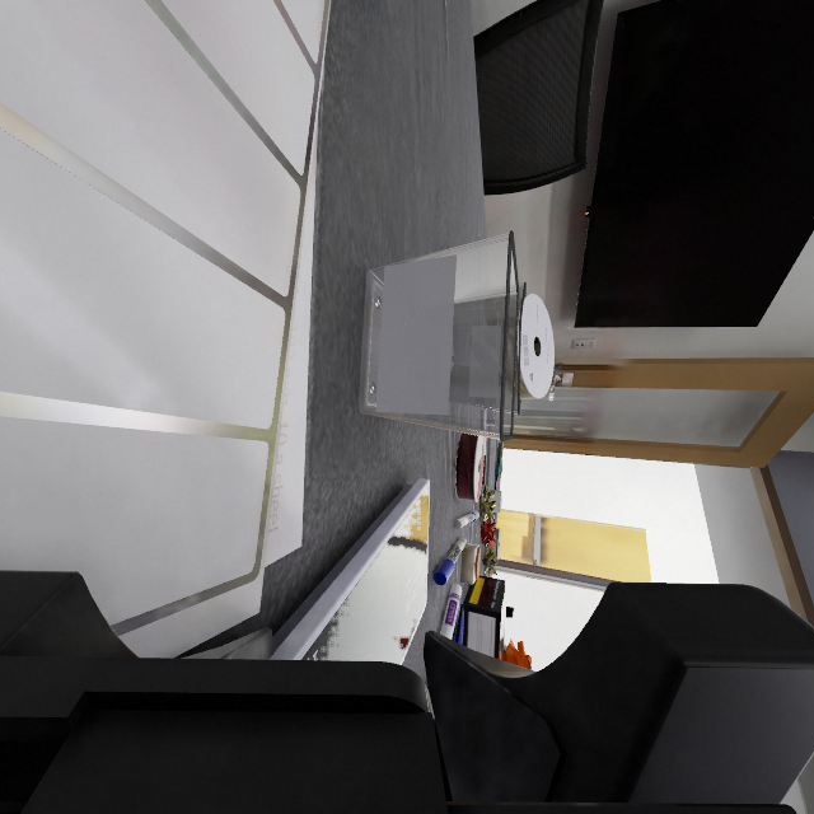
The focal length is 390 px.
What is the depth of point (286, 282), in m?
0.15
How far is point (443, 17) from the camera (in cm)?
36.1
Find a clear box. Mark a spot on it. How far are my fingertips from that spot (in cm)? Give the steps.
Where the fingertips would meet: pixel (349, 639), depth ≈ 14.3 cm
Clear box: pixel (440, 327), depth ≈ 19.6 cm
Forward = object depth - fingertip depth = 19.6 - 14.3 = 5.3 cm
Right of the fingertips ≈ 4.3 cm
Down from the fingertips ≈ -12.4 cm
Total distance = √(forward² + right² + down²) = √(5.3² + 4.3² + (-12.4)²) = 14.2 cm
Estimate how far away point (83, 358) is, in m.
0.08
